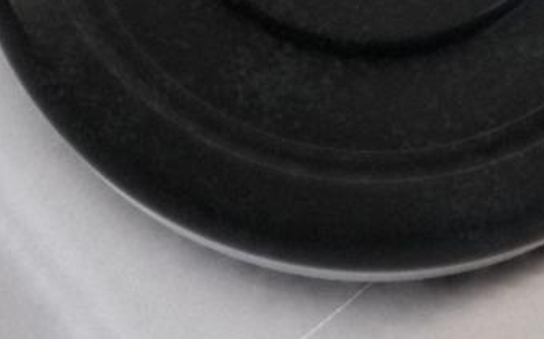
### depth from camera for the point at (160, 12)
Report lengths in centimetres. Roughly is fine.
13 centimetres

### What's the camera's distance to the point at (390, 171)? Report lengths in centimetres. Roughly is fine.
13 centimetres

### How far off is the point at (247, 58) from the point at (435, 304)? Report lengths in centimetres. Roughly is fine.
4 centimetres

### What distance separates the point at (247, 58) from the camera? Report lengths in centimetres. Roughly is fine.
13 centimetres

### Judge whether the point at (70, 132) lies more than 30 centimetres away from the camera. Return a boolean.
False

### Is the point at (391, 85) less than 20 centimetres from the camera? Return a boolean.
True

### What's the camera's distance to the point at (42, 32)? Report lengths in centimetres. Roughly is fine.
13 centimetres

